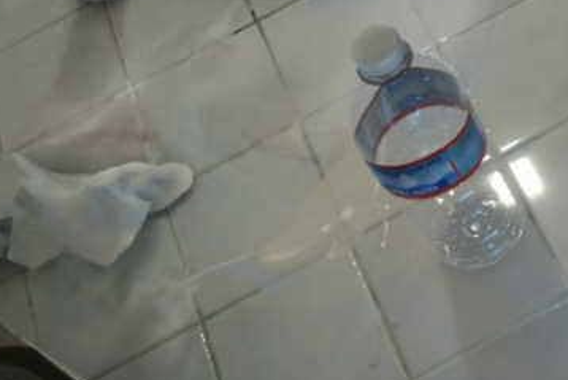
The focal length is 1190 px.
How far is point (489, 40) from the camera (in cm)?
84.4
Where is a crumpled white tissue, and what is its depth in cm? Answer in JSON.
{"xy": [13, 213], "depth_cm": 82.3}
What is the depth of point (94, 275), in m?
0.828
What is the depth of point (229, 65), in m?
0.904
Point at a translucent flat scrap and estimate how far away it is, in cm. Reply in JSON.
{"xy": [330, 253], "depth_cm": 77.6}
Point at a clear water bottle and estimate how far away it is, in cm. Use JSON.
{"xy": [462, 170], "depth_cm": 65.7}
